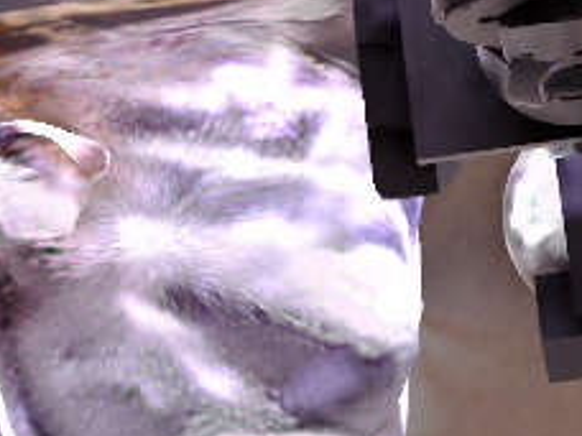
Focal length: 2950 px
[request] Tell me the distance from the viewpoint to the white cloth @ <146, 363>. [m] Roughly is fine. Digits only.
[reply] 1.01
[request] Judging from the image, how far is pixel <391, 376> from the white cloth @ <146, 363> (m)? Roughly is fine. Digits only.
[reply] 0.09
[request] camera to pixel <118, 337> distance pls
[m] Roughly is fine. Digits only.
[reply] 1.01
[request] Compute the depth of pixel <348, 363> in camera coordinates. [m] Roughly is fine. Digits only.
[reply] 1.02
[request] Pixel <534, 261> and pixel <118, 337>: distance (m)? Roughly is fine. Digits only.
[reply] 0.18
